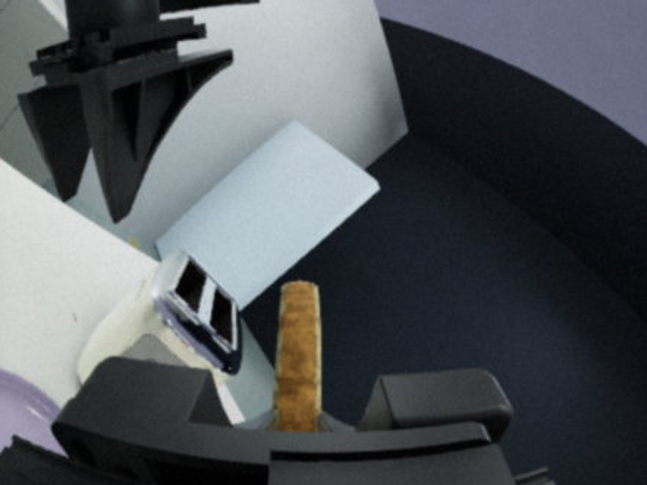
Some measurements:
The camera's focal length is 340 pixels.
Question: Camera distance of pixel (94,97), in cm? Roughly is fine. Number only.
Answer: 11

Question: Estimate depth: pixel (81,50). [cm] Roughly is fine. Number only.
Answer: 11

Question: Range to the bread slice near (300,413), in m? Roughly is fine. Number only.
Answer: 0.13

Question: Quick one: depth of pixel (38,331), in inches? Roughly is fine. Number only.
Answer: 12

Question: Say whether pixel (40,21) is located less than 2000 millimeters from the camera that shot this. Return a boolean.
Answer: true

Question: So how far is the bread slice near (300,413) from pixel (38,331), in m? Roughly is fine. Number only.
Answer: 0.40

